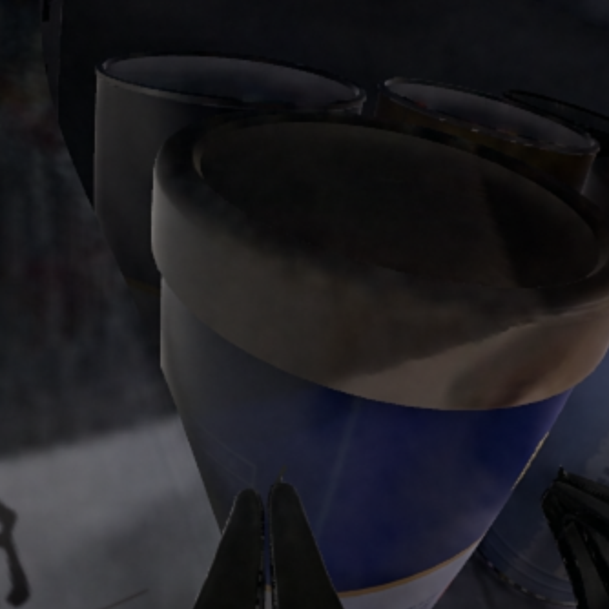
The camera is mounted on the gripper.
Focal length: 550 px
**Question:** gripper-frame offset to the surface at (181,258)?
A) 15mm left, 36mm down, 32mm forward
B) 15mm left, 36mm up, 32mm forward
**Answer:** B)

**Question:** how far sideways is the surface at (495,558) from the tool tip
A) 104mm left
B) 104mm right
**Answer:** B)

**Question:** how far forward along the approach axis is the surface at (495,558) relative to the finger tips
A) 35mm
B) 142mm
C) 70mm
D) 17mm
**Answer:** C)

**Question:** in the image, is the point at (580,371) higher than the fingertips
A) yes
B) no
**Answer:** A)

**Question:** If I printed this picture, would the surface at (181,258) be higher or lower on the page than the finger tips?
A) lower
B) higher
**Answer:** B)

